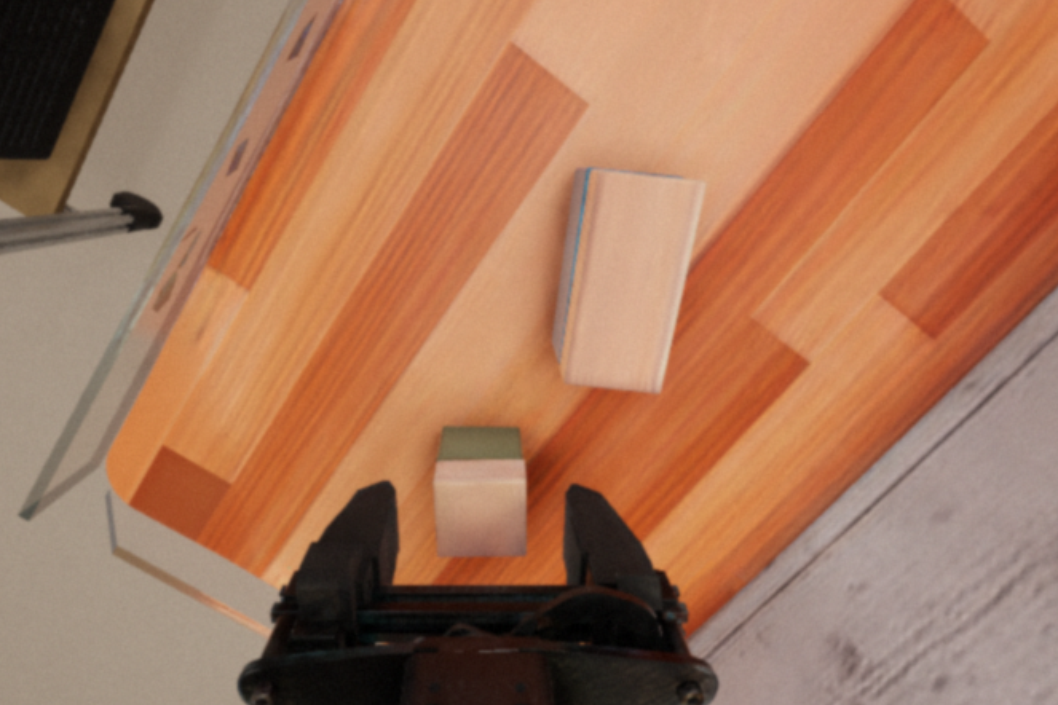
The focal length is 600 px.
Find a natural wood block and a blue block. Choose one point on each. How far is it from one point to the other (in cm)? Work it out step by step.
Natural wood block: at (643, 297), depth: about 16.7 cm
Blue block: at (578, 185), depth: about 18.4 cm
Offset in the image plane: about 4.0 cm
Depth offset = 18.4 - 16.7 = 1.7 cm
Total distance = sqrt(offset in the image plane^2 + depth offset^2) = sqrt(4.0^2 + 1.7^2) = 4.3 cm
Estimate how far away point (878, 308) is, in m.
0.211
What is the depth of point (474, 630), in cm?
13.0
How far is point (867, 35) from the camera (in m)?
0.182
